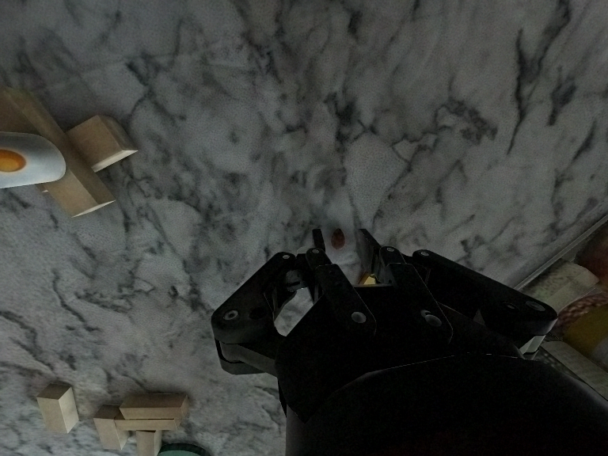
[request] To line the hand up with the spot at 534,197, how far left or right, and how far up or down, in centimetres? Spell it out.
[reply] Right: seventeen centimetres and up: three centimetres
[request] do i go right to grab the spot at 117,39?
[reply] No
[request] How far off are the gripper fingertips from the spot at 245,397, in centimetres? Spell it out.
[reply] Twenty-six centimetres
